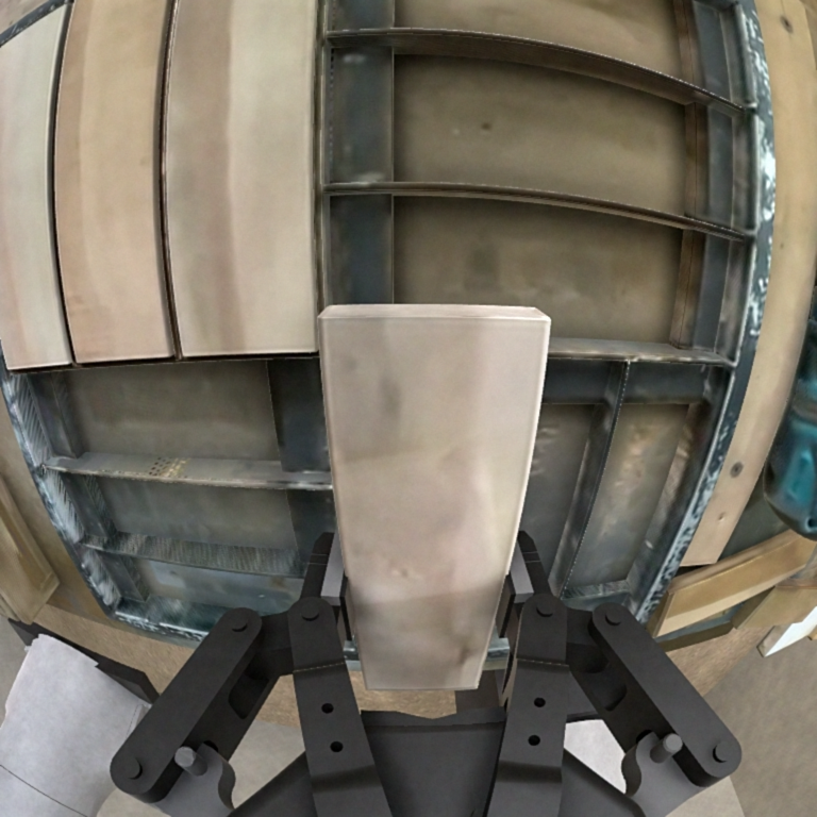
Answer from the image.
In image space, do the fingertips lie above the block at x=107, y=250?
No.
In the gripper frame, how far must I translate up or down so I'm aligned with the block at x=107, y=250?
Roughly 10.3cm up.
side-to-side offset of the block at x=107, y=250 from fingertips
10.1cm left, approximately.
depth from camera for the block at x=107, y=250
That's 9.9cm.
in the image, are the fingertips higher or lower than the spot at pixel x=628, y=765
The fingertips are higher in the image.
